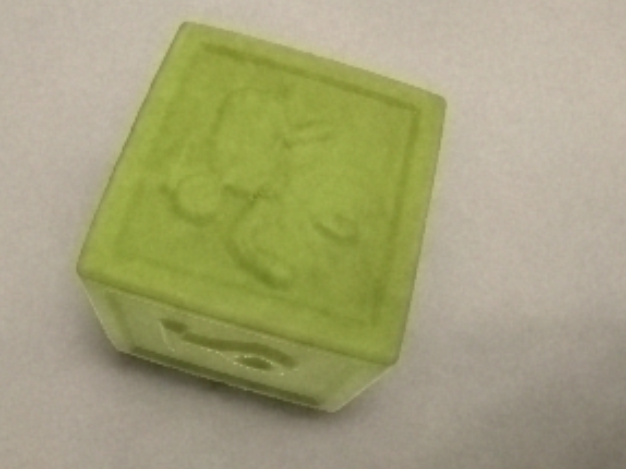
**Question:** How wide should I open the fingers to get around the lime green cube @ (249,164)?
(A) 2 cm
(B) 3 cm
(C) 5 cm
**Answer:** C

**Question:** From where this photo was taken, how far away is the lime green cube @ (249,164)?
(A) 3 cm
(B) 6 cm
(C) 11 cm
**Answer:** C

